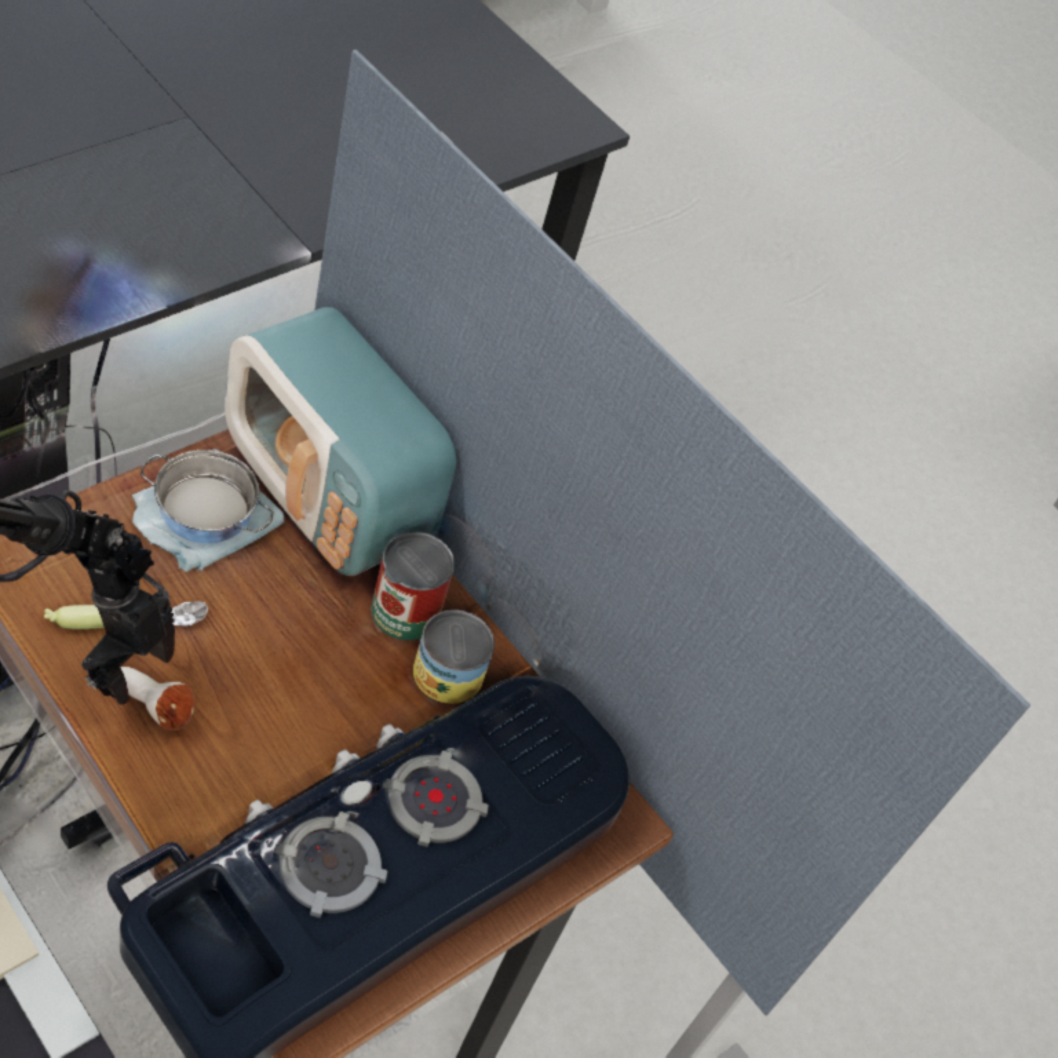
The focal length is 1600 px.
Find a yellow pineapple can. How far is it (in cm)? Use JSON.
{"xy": [456, 690], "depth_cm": 145.4}
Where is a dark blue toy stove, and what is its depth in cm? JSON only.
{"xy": [252, 941], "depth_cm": 128.6}
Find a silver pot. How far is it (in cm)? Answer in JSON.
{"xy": [185, 499], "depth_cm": 156.6}
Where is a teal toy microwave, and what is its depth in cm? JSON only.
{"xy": [324, 387], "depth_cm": 148.6}
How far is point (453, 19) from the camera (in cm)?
206.0
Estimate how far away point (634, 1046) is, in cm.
200.6
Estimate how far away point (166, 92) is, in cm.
188.7
